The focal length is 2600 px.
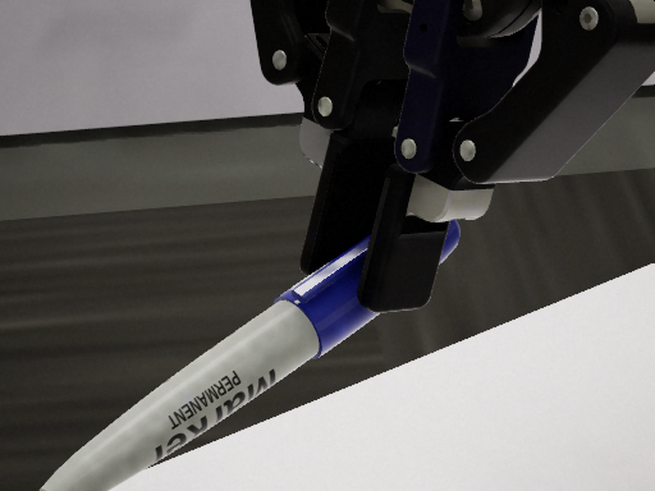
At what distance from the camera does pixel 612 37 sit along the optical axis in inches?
22.89

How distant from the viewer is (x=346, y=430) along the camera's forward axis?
0.83 metres

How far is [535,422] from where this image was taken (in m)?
0.83

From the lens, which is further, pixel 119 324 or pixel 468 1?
pixel 119 324

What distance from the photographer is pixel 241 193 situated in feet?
7.30

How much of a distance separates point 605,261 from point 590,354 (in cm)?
126.0

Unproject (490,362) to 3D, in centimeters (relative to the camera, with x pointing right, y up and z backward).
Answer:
(5.4, -3.9, -86.4)

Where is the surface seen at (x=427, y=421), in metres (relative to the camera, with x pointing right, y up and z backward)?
(0.032, -0.057, -0.837)

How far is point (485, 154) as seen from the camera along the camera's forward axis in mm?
609

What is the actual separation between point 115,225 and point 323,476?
1.39 m

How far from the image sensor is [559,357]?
2.841ft

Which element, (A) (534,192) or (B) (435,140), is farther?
(A) (534,192)

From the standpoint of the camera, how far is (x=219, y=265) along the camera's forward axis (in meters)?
2.13

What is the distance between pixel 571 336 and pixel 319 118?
0.25 m

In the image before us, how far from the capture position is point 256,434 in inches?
32.83

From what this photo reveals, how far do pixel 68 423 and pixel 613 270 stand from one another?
469 mm

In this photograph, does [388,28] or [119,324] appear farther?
[119,324]
